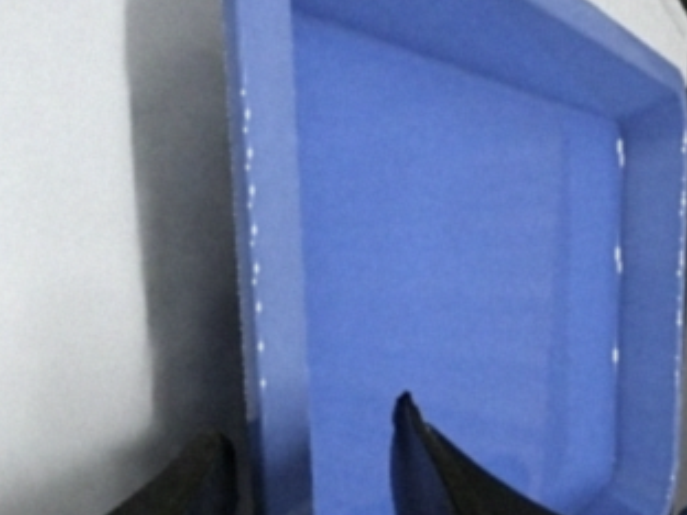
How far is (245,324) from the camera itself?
9.0 centimetres

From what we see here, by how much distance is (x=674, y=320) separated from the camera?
1.068ft

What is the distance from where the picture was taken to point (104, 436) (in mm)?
99

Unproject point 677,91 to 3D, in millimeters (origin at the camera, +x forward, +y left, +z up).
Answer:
(305, -164, 79)

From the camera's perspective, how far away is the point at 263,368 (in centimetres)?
8.9

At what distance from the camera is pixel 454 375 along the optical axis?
0.196 metres

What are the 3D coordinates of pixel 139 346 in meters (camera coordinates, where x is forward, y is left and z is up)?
(0.106, 0.044, -0.020)

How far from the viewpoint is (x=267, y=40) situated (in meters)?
0.091

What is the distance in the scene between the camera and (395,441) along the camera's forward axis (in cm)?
10.0

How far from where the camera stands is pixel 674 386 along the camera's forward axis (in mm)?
326

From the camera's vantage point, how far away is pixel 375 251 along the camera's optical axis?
0.161 m

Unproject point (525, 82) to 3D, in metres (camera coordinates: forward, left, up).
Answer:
(0.227, -0.067, 0.064)

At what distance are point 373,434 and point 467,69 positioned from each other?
0.128m
